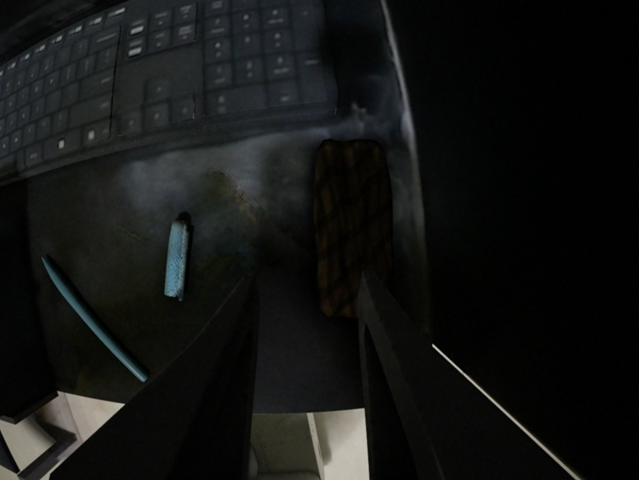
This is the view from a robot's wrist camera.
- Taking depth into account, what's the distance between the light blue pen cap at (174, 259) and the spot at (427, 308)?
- 16.7 centimetres
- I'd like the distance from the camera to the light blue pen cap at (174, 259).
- 18.1 centimetres
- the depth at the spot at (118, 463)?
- 3.1 centimetres
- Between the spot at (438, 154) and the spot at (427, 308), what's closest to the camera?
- The spot at (438, 154)
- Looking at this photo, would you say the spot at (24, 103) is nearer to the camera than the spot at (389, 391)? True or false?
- False
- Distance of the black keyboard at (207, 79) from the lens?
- 17.5 centimetres
